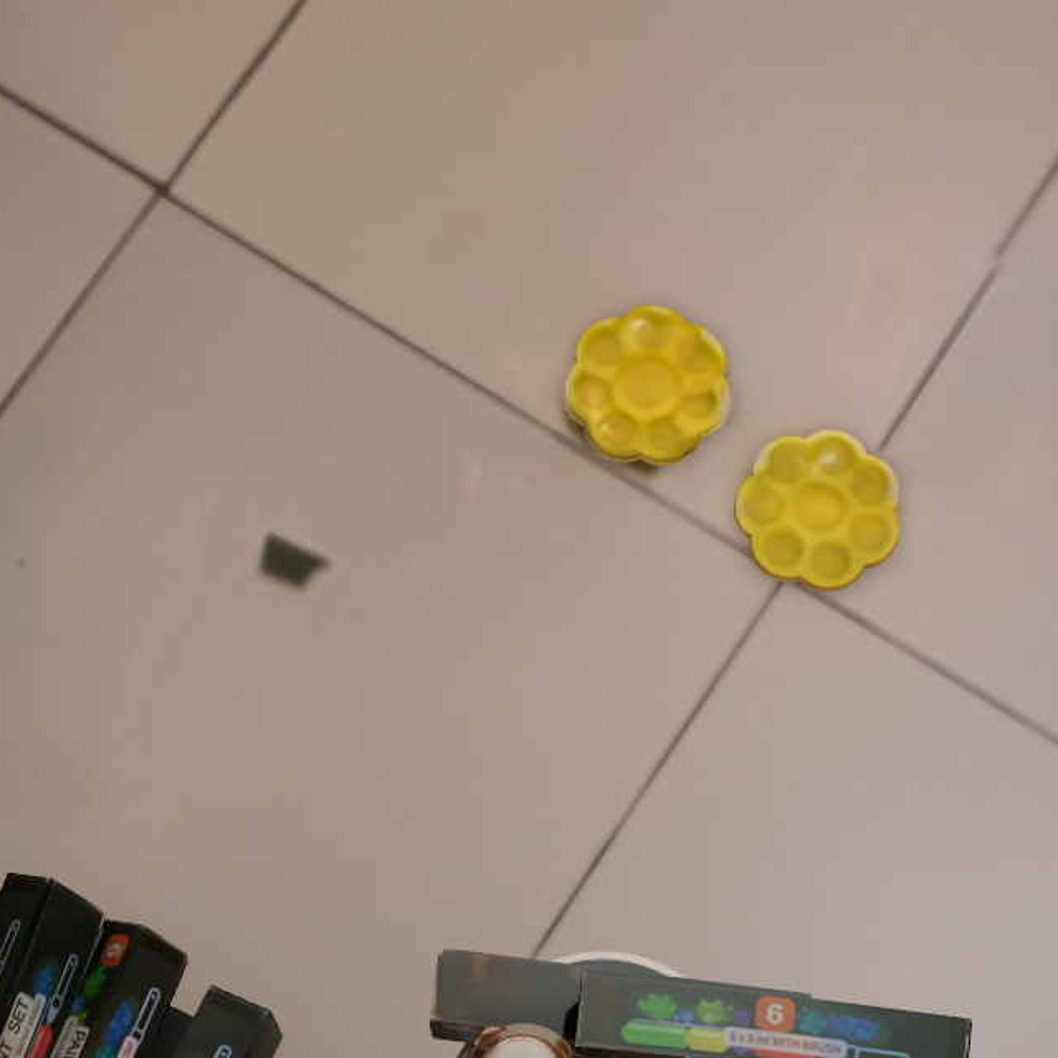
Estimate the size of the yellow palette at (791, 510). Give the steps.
Actual size: about 8.9 cm
Endpoints: (733, 510), (897, 510)
Size in pixels = 897 - 733 = 164 px
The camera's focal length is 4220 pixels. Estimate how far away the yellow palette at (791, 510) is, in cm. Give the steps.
Distance = focal length * actual size / size in pixels = 4220 * 8.9 / 164 = 229.0 cm
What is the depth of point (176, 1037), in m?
2.147
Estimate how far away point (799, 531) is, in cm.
230.0
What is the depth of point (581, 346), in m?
2.336
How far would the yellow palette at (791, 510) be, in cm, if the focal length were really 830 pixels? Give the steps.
Distance = focal length * actual size / size in pixels = 830 * 8.9 / 164 = 45.0 cm
